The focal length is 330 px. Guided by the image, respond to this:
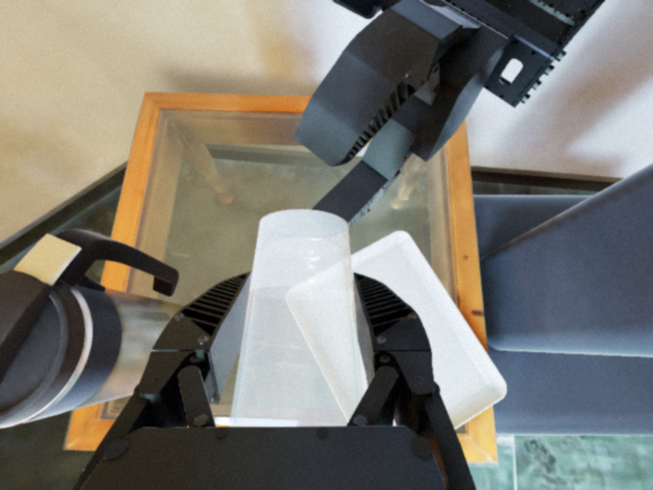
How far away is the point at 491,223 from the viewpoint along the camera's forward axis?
2.240 ft

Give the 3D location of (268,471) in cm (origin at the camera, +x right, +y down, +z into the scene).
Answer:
(-1.3, 4.9, 7.2)

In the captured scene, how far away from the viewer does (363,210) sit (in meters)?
0.26

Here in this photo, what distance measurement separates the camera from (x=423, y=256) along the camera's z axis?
20.39 inches

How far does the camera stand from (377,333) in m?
0.14

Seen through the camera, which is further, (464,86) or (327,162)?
(464,86)

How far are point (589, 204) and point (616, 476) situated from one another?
81.3cm

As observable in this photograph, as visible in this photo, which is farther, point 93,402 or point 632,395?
point 632,395

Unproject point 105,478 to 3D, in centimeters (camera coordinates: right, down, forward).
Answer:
(-4.7, 5.0, 7.1)

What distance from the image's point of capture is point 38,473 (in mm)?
783

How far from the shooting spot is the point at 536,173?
3.064 feet

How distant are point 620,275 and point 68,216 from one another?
3.939 ft

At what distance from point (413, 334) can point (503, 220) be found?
0.65 meters

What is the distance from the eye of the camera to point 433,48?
134mm

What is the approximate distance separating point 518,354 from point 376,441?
651mm

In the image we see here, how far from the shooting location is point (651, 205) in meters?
0.30

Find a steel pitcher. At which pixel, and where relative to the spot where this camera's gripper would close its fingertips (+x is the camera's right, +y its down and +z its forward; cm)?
(139,320), offset (-15.6, 4.3, 10.8)

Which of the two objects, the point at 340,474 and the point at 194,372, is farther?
the point at 194,372
